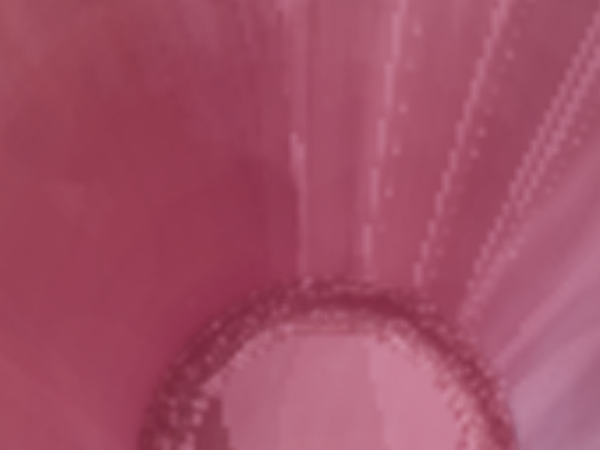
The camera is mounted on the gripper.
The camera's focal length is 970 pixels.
How far does the camera sit from the spot at (453,69), in cm? approx. 10.7 cm
How far does the camera sit from the spot at (255,320), in cm? approx. 14.9 cm
How far does the camera sit from the spot at (170,227), in cm? approx. 12.4 cm
How far does the camera sit from the spot at (199,180), in cm? approx. 12.1 cm
How far does the camera sit from the spot at (292,438), in cm? approx. 14.1 cm
